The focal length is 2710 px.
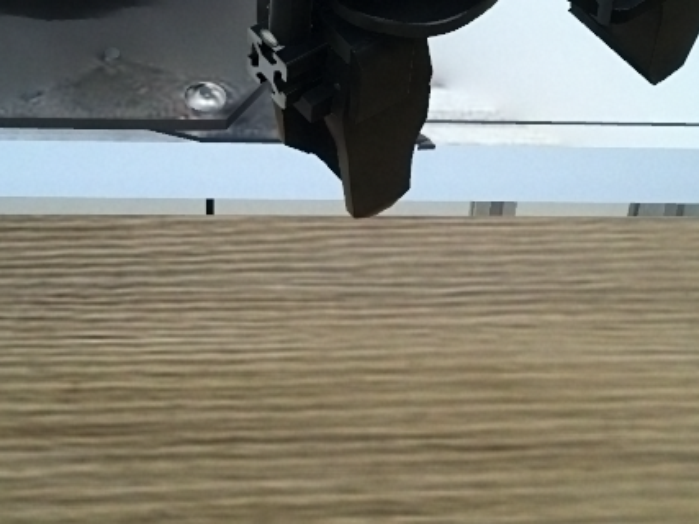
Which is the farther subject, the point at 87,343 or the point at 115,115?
the point at 115,115

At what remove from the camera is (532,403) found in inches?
23.48

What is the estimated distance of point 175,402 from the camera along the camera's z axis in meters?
0.591

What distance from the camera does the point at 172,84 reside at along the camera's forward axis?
666 mm

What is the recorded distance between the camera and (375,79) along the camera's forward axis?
41.9 cm

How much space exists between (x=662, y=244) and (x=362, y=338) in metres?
0.077

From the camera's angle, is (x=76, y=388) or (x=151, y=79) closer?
(x=76, y=388)

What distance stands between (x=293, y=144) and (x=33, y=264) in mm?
166

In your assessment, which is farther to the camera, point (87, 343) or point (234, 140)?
point (234, 140)

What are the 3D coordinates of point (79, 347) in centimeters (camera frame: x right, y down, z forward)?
(-6.0, 1.9, 59.9)

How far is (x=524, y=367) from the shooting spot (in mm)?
603

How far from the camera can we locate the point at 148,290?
612 mm

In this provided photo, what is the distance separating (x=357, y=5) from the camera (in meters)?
0.412

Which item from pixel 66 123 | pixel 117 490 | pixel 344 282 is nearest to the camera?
pixel 117 490

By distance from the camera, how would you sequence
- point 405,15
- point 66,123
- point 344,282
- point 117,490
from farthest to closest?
point 66,123 > point 344,282 > point 117,490 > point 405,15

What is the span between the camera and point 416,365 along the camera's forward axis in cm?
60.2

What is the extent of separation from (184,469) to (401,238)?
0.275 ft

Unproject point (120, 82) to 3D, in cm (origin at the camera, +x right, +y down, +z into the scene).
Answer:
(-5.6, -4.4, 66.5)

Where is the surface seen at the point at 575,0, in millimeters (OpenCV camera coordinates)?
(34, -39, 406)

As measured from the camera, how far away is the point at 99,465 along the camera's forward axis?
57.8cm

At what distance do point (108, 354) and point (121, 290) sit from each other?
19 millimetres

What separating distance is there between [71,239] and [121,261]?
0.013m

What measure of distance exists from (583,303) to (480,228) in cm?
3.2
